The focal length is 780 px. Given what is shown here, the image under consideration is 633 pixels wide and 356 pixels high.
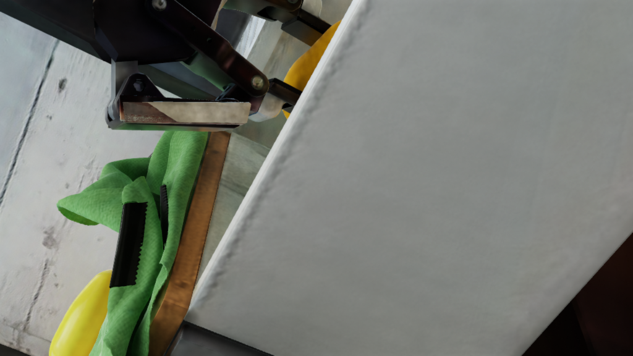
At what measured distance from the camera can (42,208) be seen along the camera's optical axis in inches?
24.57

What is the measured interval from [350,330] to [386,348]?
20 millimetres

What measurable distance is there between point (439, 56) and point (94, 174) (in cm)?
39.1

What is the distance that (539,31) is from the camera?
0.276m

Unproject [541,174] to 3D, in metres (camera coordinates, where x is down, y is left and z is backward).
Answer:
(-0.001, -0.088, -0.307)

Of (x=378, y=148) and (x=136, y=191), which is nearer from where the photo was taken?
(x=378, y=148)

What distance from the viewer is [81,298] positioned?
552 millimetres

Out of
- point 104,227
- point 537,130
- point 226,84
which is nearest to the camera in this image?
point 537,130

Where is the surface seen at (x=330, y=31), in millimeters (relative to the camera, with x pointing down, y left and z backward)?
(-69, -7, -367)

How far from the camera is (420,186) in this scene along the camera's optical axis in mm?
312

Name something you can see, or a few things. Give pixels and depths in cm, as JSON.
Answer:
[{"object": "green towel", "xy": [139, 219], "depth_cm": 39.1}]

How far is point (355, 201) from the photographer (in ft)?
1.038

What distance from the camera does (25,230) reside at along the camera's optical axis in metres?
0.636

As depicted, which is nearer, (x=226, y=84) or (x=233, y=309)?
(x=233, y=309)

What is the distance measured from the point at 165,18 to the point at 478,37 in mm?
143

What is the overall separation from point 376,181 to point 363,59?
5.3 cm

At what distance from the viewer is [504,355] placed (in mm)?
358

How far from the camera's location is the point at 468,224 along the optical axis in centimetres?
32.1
